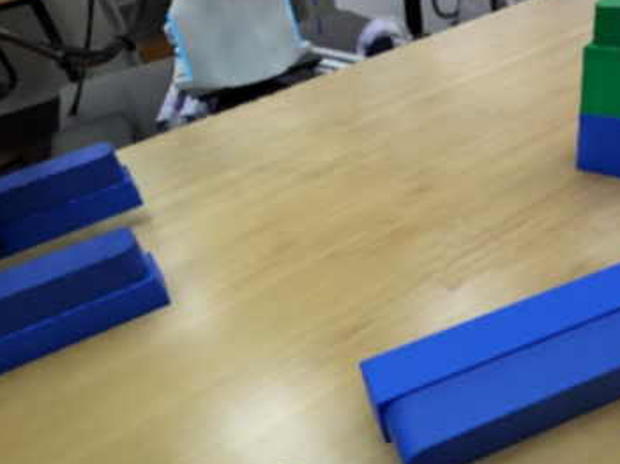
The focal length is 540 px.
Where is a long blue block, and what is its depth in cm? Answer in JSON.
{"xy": [105, 193], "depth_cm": 35.3}
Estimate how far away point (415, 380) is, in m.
0.19
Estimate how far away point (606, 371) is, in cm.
18.5
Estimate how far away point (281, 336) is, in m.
0.27
